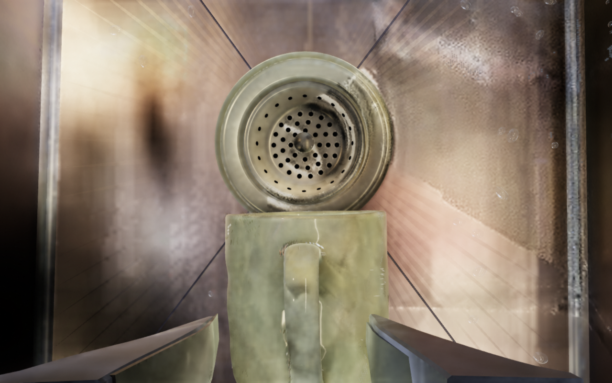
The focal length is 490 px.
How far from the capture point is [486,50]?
0.309 m

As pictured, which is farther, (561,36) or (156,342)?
(561,36)

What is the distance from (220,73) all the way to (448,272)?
0.638ft

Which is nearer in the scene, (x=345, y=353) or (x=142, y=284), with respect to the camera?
(x=345, y=353)

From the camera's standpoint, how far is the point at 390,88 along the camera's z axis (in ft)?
1.028

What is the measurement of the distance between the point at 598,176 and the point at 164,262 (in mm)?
267

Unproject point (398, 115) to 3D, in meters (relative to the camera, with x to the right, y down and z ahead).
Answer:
(0.059, -0.049, 0.312)

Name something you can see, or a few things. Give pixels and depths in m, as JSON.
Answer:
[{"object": "sink strainer", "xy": [310, 130], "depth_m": 0.339}]

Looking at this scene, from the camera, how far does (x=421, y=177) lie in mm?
309

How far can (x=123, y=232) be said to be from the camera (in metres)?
0.318

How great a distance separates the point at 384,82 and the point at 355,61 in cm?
2.3

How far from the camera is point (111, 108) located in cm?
32.2

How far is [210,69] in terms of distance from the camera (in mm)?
321

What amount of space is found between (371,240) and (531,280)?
129 millimetres

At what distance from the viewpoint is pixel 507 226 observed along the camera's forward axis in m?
0.303

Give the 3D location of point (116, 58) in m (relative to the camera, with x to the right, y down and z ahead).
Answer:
(-0.125, -0.088, 0.323)

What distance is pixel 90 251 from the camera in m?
0.318

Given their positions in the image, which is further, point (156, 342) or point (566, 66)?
point (566, 66)
